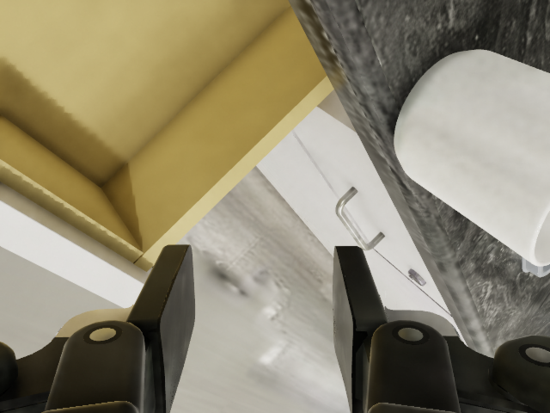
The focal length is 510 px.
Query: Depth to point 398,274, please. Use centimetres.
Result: 75.0 cm
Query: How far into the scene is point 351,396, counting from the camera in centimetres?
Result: 9.6 cm
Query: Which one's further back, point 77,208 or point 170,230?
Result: Point 170,230
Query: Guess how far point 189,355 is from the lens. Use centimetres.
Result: 177.6 cm
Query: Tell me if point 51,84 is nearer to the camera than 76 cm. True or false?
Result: True
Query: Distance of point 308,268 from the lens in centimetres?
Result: 190.5 cm
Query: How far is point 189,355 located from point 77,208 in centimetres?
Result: 159.9 cm
